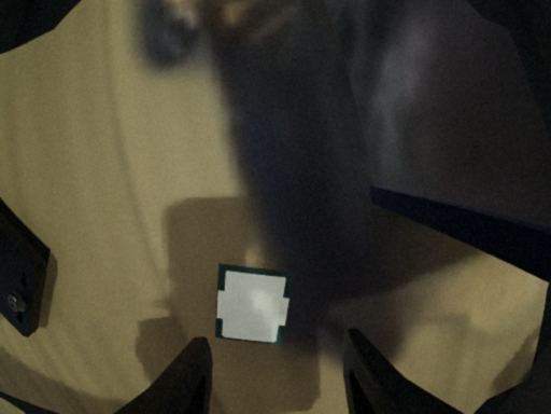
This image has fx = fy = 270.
Prompt: What's the camera's distance to the surface at [428, 35] (m)?
Response: 0.052m.

Prompt: Check whether the distance from the camera to the surface at [171, 378] exceeds 0.1m.
Response: No.

Prompt: How far back from the lens is the surface at [30, 309] (m)?
Response: 0.108m.

Prompt: how far behind the surface at [449, 133], depth-wise, is the surface at [217, 285] (m)?
Response: 0.072m.

Prompt: The surface at [411, 198] is how far from the camera (m)?
Response: 0.085m.

Prompt: Find the depth of the surface at [2, 221]. Report lengths in m.
Response: 0.105m.

